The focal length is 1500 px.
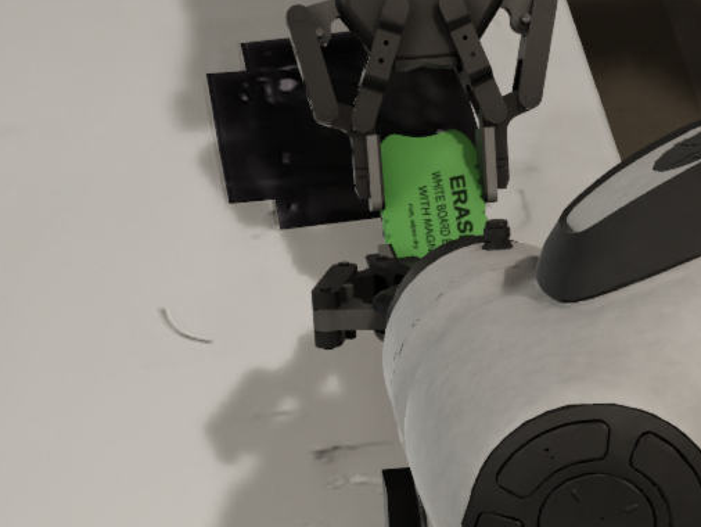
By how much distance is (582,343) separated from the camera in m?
0.420

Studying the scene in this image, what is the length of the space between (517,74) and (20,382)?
0.307 m

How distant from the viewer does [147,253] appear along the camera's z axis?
855 millimetres

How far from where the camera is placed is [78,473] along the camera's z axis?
767mm

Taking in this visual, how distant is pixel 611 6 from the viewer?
205.4cm

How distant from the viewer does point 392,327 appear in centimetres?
55.3

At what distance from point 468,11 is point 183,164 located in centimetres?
22.1

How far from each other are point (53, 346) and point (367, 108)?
21.8 cm

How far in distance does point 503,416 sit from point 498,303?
80 millimetres

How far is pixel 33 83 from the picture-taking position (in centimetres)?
93.6

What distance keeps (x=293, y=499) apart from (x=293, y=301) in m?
0.125

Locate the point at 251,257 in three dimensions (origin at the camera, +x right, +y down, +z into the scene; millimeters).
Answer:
(-56, -3, 852)

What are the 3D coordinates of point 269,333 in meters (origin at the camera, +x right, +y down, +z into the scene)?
(-0.044, 0.038, 0.820)

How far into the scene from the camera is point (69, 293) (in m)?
0.838

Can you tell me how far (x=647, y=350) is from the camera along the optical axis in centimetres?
41.1

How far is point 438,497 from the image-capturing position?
426 mm

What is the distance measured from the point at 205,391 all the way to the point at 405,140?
0.554 feet

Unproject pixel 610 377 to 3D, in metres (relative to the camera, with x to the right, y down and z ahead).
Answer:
(0.070, 0.031, 0.401)
